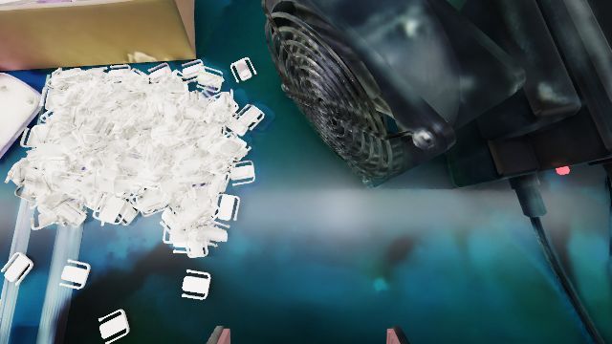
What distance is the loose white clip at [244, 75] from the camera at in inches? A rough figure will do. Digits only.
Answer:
9
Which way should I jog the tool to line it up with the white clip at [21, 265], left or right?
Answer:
left
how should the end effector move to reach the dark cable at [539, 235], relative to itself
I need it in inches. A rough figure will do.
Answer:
7 to the right, 2 up, 1 forward
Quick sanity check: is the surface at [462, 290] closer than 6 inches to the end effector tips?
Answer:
Yep
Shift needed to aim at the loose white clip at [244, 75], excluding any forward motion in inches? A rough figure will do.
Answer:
2 to the left, 7 up
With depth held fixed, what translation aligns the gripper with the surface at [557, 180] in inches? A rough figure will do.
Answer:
8 to the right, 3 up
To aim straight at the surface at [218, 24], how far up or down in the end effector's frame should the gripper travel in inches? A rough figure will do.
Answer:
9 up
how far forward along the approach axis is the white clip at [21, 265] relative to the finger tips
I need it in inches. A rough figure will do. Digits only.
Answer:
2
